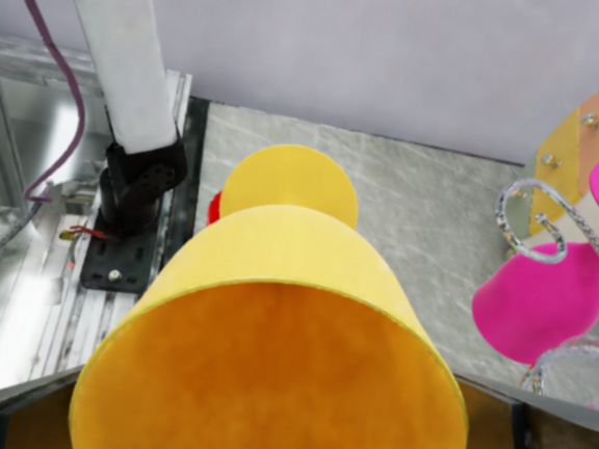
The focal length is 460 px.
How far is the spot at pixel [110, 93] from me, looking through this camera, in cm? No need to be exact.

38cm

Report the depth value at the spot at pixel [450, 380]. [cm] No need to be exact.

9cm

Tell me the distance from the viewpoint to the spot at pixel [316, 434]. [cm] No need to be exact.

15cm

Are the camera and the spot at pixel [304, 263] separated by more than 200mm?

nope

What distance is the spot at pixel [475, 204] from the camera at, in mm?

779mm

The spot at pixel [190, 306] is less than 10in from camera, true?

yep

